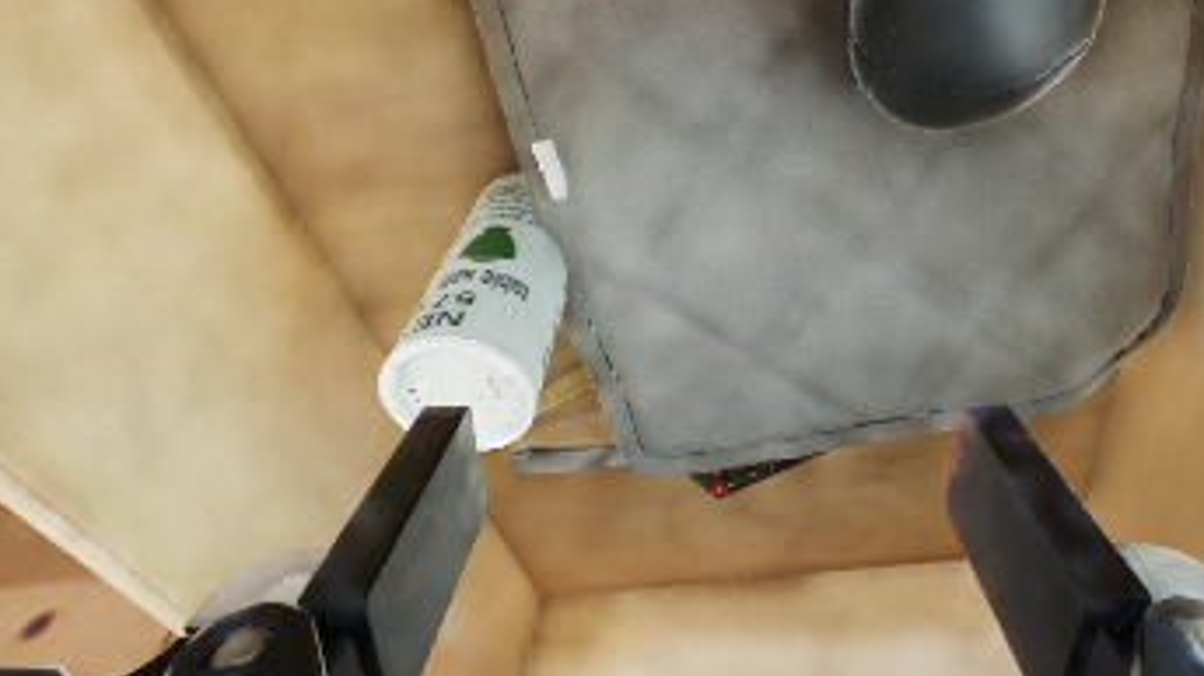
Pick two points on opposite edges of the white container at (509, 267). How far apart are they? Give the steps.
Real size ≈ 3.9 cm
Opposite edges: (430, 284), (549, 351)
Size in pixels = √((549 - 430)² + (351 - 284)²) = 137 px
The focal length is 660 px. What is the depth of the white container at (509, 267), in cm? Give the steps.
Depth = focal length · real size / size in pixels = 660 · 3.9 / 137 = 18.8 cm
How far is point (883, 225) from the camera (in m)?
0.226
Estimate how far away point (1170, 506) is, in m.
0.274
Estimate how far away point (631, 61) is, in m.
0.204
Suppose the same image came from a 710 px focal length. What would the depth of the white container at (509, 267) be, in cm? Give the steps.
Depth = focal length · real size / size in pixels = 710 · 3.9 / 137 = 20.2 cm
